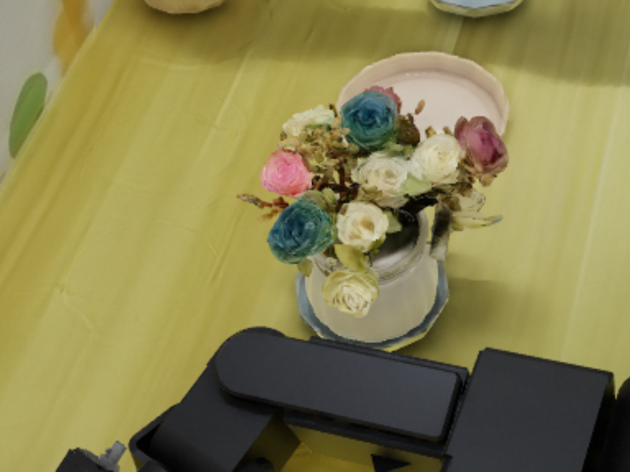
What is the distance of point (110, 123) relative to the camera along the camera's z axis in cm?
114.4

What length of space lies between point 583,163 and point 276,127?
0.813 feet

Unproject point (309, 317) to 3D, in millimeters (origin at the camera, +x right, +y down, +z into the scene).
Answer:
(-4, 58, 990)

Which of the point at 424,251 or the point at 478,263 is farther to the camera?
the point at 478,263

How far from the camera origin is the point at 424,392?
2.591 ft

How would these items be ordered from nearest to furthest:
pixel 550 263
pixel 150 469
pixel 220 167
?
pixel 150 469, pixel 550 263, pixel 220 167

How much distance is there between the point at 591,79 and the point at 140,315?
41.7cm

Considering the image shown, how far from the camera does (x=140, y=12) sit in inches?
48.63

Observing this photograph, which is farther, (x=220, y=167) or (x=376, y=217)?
(x=220, y=167)

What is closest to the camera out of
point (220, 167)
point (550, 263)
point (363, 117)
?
point (363, 117)

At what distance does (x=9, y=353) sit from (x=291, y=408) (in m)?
0.278

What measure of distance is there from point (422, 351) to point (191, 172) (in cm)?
25.5

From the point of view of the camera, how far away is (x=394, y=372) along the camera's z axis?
80.0 centimetres

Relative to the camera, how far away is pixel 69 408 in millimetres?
959

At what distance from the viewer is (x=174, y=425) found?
0.836 metres

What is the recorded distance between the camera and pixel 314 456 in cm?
91.3

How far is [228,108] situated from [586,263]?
1.076 ft

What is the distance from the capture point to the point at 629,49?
1.146 m

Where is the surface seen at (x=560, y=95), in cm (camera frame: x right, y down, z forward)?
(19.9, -11.4, 111.7)

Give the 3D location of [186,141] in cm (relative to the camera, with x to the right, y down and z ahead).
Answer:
(-10.4, -7.6, 112.2)

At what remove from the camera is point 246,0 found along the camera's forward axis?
4.043 feet

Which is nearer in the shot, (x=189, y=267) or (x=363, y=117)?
(x=363, y=117)

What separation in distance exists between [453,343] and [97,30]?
1.525ft
